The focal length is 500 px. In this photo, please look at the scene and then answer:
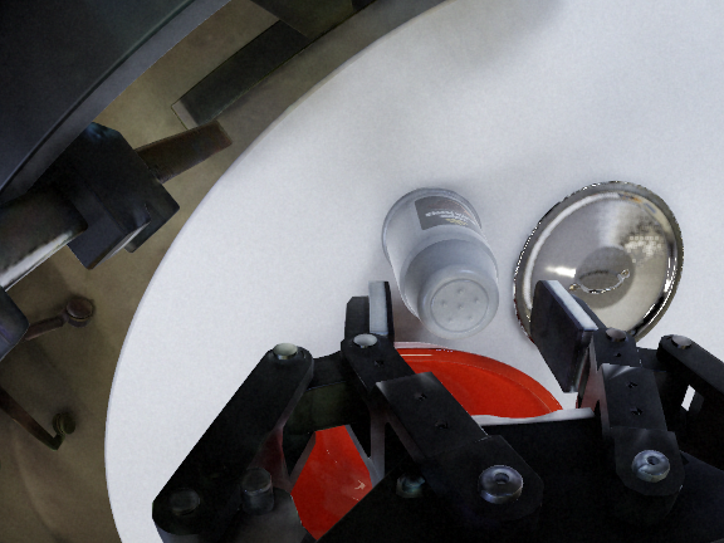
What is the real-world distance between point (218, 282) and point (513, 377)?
5.61 inches

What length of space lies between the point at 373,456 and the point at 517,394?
128mm

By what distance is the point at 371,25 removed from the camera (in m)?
0.842

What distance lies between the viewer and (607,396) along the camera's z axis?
3.48 inches

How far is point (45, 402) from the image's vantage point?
118.4 cm

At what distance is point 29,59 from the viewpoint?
90 millimetres

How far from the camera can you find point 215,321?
244mm

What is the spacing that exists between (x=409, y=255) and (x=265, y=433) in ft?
0.327

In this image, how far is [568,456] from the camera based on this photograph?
82mm

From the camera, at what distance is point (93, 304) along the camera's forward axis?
3.486 ft

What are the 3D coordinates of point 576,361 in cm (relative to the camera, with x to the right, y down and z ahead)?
(6.0, 2.6, 12.9)

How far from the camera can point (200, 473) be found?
8.0 centimetres

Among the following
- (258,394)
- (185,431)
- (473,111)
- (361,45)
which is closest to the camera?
(258,394)

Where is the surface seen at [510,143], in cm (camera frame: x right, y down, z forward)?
(6.6, -5.6, 20.9)

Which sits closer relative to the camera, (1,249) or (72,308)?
(1,249)

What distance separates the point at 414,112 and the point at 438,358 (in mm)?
103

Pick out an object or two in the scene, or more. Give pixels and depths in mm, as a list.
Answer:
- grey container (433, 230): 177 mm

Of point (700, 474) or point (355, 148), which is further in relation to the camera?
point (355, 148)
